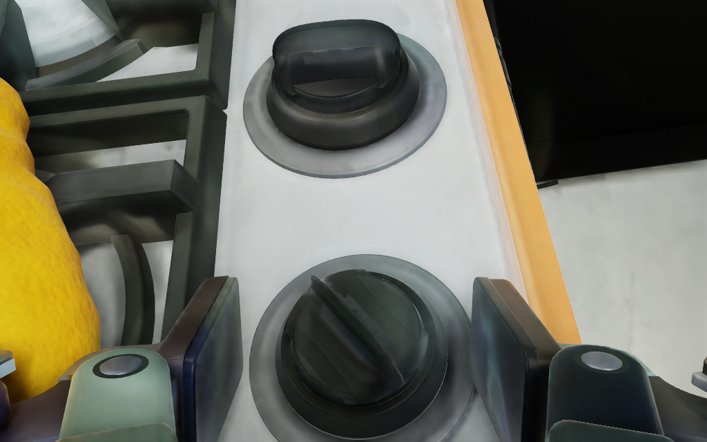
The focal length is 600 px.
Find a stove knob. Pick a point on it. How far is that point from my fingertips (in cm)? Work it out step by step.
Where the fingertips would meet: pixel (356, 325), depth ≈ 12.7 cm
Stove knob: pixel (331, 347), depth ≈ 12.0 cm
Ahead = object depth - fingertip depth = 12.0 - 12.7 = -0.7 cm
Right of the fingertips ≈ -0.5 cm
Down from the fingertips ≈ 0.3 cm
Distance = √(ahead² + right² + down²) = √((-0.7)² + (-0.5)² + 0.3²) = 0.9 cm
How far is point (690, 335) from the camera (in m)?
0.714
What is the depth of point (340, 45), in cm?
16.0
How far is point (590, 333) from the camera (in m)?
0.729
